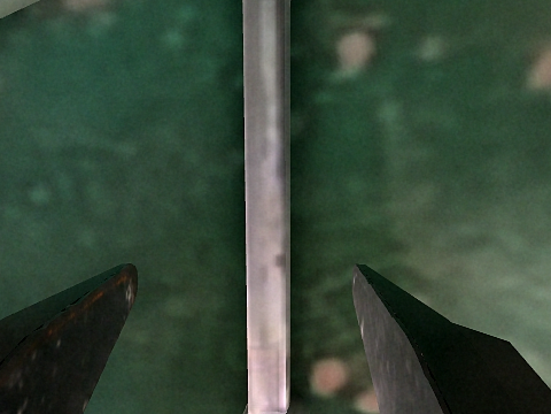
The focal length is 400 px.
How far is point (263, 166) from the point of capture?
9.6cm

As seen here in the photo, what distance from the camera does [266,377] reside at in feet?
0.357

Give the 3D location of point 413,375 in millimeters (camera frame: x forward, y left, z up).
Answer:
(46, -15, -19)

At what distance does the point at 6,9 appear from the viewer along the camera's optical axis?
92 millimetres

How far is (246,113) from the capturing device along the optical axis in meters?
0.094

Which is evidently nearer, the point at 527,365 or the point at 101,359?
the point at 527,365

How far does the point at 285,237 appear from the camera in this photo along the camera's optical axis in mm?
101

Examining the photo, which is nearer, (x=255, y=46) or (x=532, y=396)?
(x=532, y=396)

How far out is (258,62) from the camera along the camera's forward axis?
0.298 ft

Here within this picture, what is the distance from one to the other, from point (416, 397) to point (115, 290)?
5.2 cm

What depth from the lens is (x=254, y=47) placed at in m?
0.090

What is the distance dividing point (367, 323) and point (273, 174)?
1.66 inches

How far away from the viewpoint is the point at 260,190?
98mm

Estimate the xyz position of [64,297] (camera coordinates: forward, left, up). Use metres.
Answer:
(0.062, 0.032, -0.013)

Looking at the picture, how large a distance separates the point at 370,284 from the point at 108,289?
0.044m

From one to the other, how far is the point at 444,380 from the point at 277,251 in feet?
0.203

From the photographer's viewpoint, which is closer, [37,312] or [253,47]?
[37,312]
